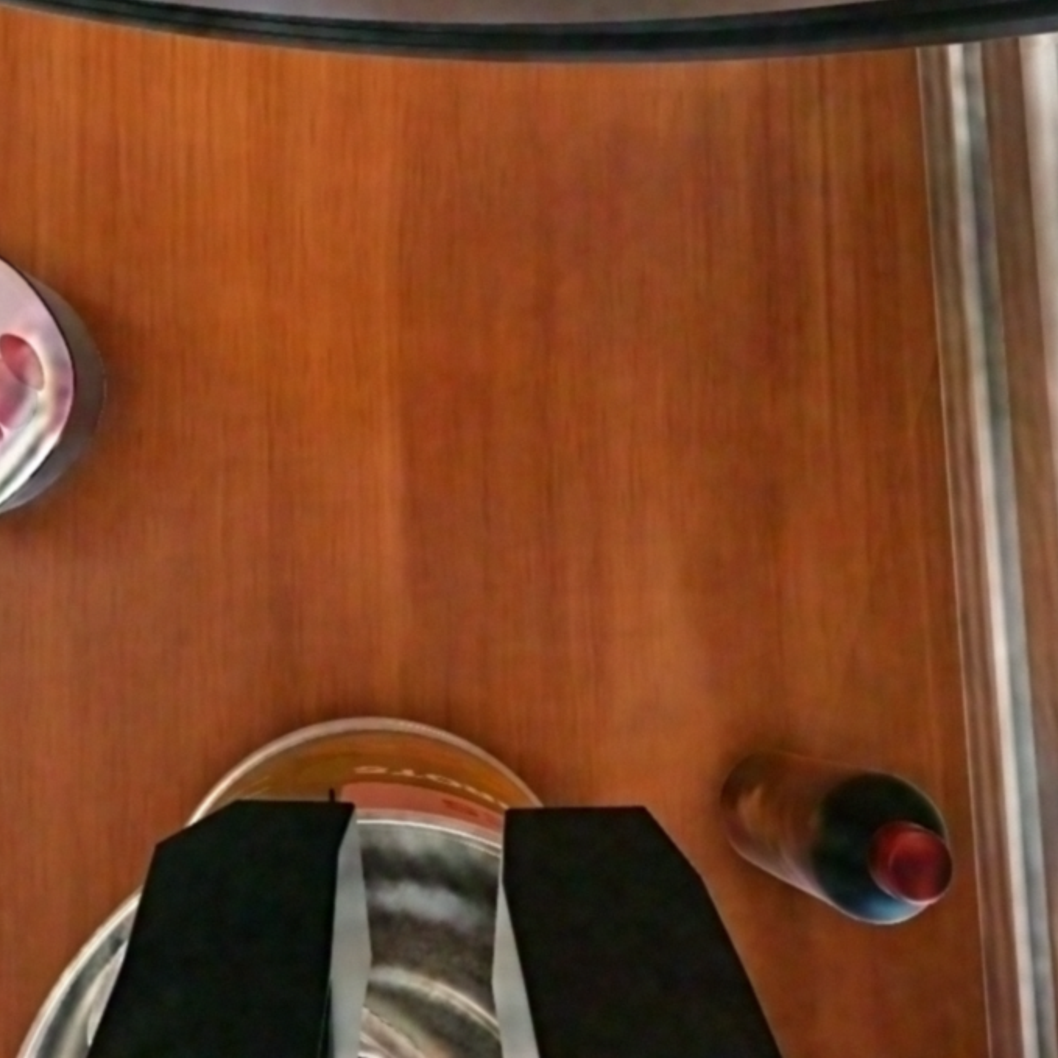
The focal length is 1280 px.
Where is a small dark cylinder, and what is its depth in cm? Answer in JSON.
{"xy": [809, 825], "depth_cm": 15.5}
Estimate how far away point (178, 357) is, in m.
0.206
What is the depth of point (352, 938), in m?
0.101
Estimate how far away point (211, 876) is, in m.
0.090
